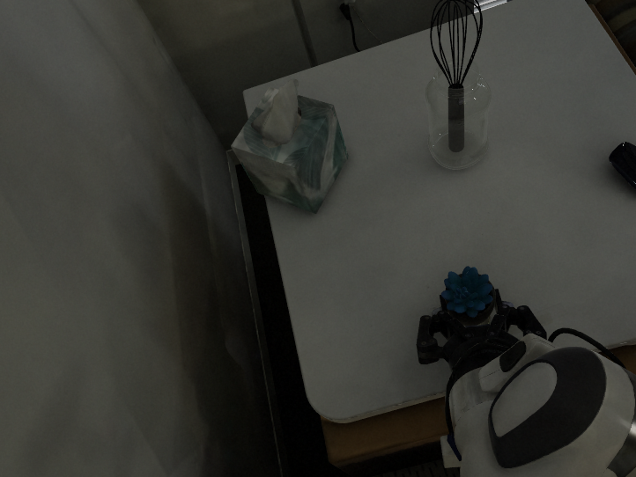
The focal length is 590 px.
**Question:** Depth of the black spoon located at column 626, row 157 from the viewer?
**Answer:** 32.3 inches

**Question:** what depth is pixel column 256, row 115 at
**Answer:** 33.7 inches

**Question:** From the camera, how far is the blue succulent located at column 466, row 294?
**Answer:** 27.3 inches

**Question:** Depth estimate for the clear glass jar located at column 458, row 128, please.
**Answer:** 31.4 inches

